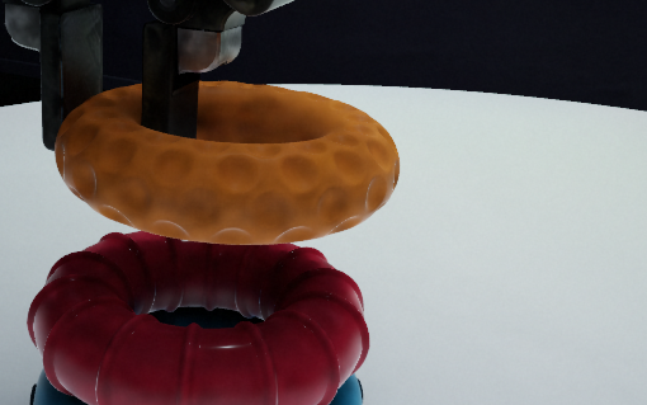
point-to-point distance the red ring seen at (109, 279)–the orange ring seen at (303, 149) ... 0.08 m
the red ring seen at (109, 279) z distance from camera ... 0.26 m
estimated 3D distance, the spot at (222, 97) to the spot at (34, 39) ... 0.05 m
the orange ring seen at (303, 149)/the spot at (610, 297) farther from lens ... the spot at (610, 297)
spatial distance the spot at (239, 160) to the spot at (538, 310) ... 0.22 m
